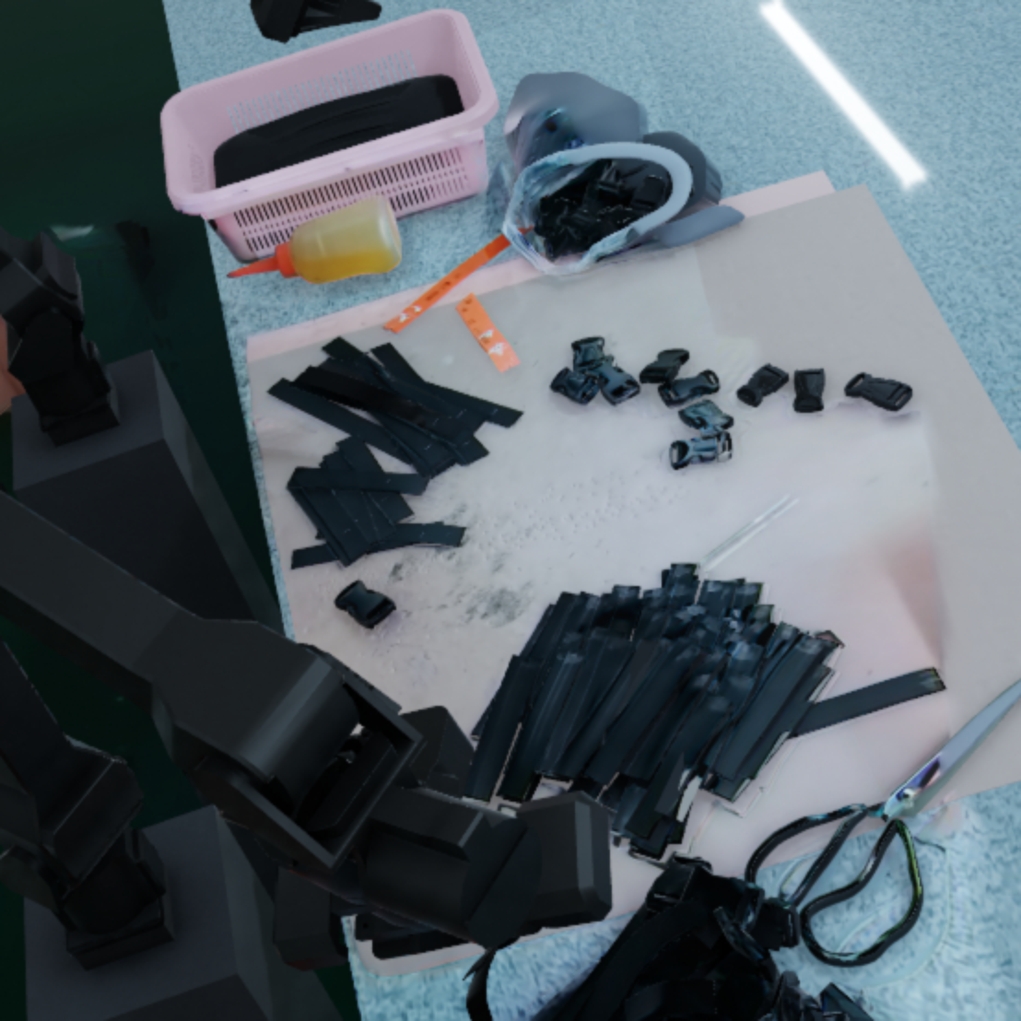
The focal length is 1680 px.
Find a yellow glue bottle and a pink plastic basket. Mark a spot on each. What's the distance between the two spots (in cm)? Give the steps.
Yellow glue bottle: at (330, 244), depth ≈ 154.0 cm
Pink plastic basket: at (434, 150), depth ≈ 157.6 cm
Gap in the image plane ≈ 13.2 cm
Depth gap = 157.6 - 154.0 = 3.6 cm
Straight-line distance = √(gap in the image plane² + depth gap²) = √(13.2² + 3.6²) = 13.7 cm
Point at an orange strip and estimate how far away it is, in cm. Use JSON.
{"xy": [483, 327], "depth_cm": 147.3}
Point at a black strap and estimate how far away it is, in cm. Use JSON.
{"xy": [354, 544], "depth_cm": 130.9}
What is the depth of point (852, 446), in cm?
126.0
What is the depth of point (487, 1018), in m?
0.869
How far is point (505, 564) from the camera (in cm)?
126.0
